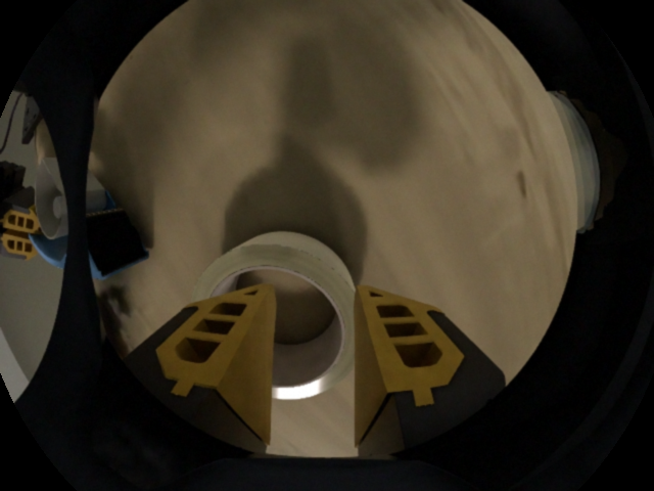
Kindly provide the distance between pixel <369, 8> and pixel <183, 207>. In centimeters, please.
22.2 cm

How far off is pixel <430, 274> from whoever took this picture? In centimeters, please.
16.9 cm

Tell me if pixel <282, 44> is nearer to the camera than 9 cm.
No

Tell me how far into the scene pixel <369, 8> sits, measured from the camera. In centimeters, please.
12.9 cm

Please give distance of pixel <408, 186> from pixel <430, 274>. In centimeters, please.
6.7 cm

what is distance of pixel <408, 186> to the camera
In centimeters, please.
15.8 cm

